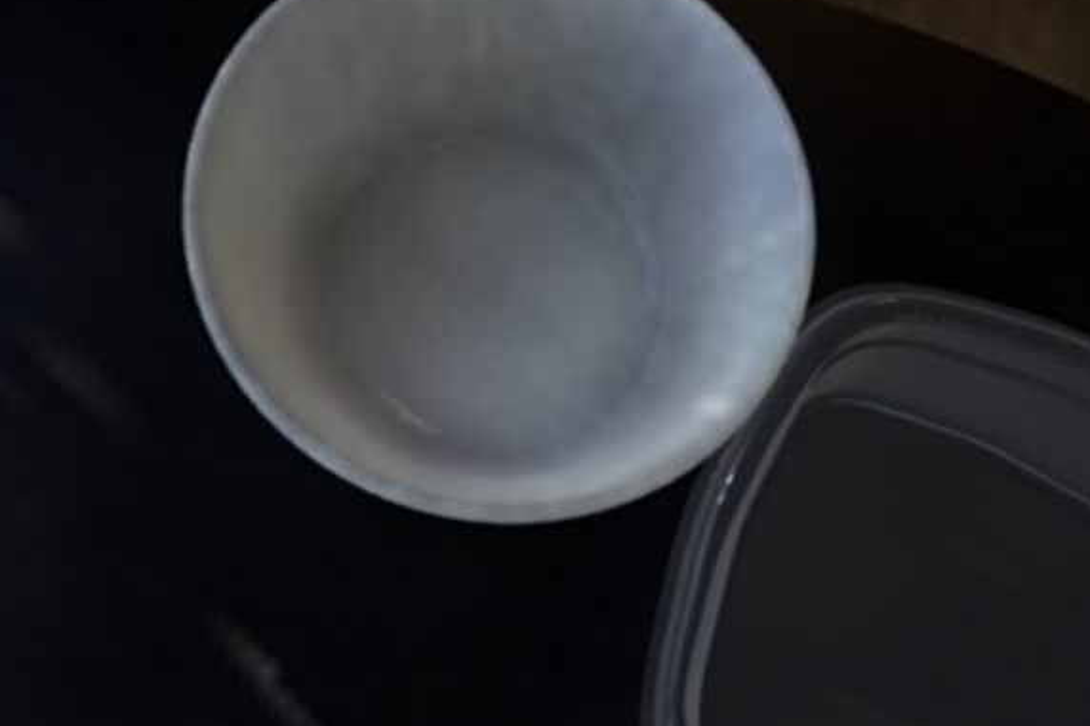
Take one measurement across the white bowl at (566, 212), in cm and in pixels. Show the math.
Real size ≈ 15.9 cm
Edge pixels: (182, 221), (815, 221)
Apparent size = 815 − 182 = 633 px
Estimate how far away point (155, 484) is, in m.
0.335
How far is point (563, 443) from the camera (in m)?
0.340
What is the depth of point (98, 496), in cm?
33.2
